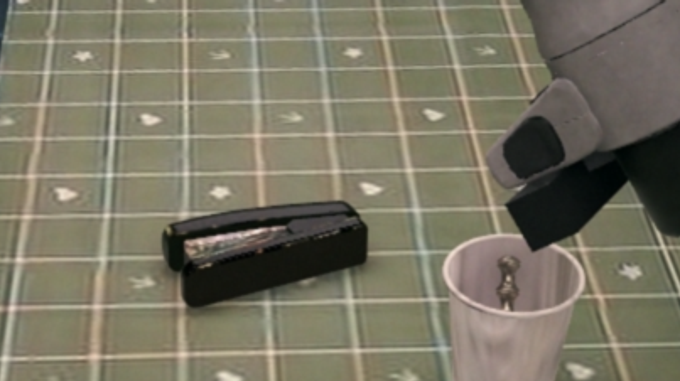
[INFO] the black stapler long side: 12 centimeters
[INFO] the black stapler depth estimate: 101 centimeters
